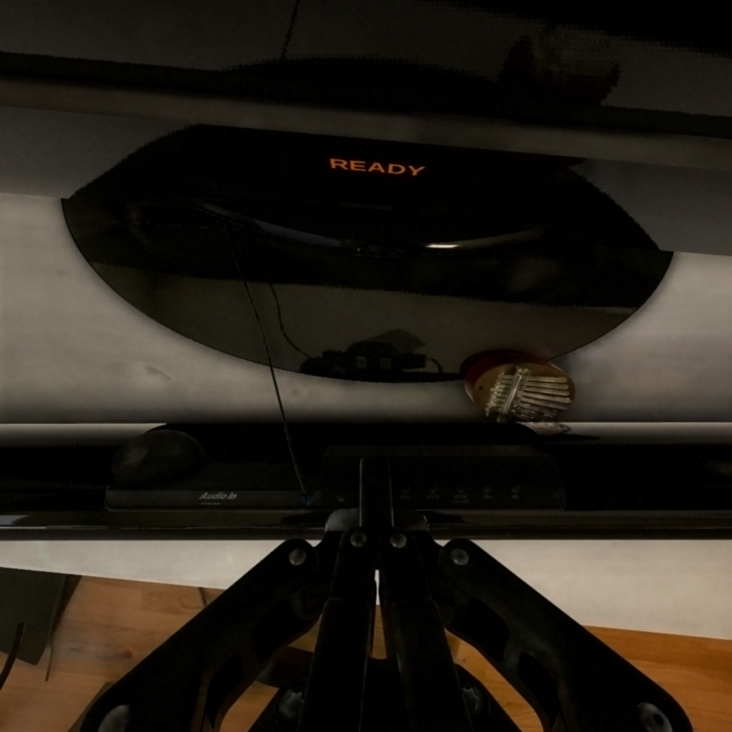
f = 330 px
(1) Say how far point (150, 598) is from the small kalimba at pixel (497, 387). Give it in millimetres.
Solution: Roughly 1136 millimetres.
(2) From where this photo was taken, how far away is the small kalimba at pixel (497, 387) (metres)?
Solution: Roughly 0.208 metres.
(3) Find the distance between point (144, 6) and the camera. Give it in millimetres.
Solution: Roughly 78 millimetres.
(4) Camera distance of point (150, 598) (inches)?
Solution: Roughly 35.4 inches.
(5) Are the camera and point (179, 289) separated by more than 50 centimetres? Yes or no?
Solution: No.
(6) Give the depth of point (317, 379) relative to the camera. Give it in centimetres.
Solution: Roughly 23.5 centimetres.
